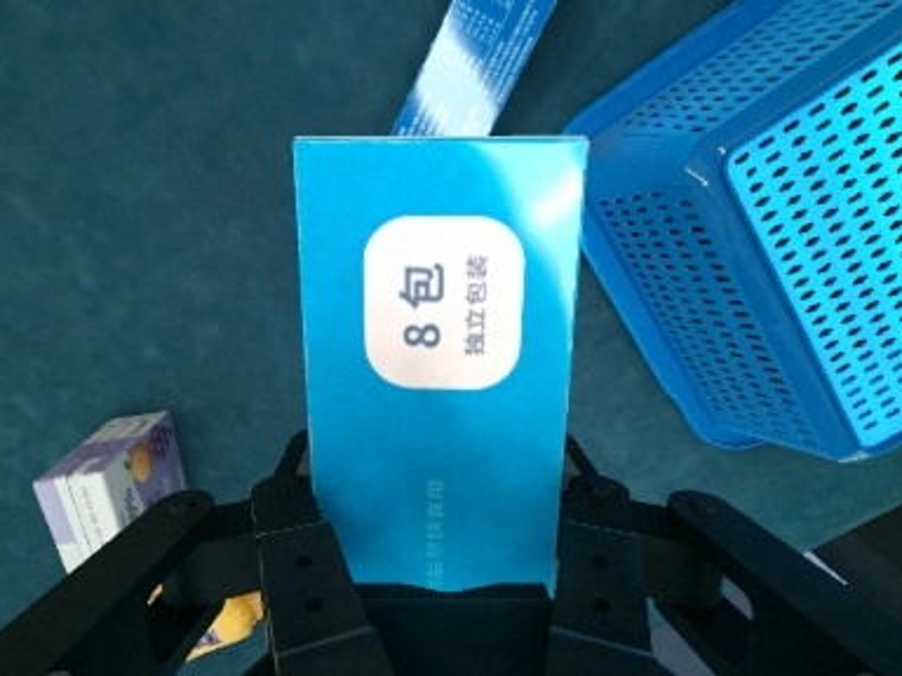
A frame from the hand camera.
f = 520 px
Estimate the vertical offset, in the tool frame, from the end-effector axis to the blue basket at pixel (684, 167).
8.3 centimeters up

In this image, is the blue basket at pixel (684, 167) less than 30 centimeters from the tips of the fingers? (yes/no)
yes

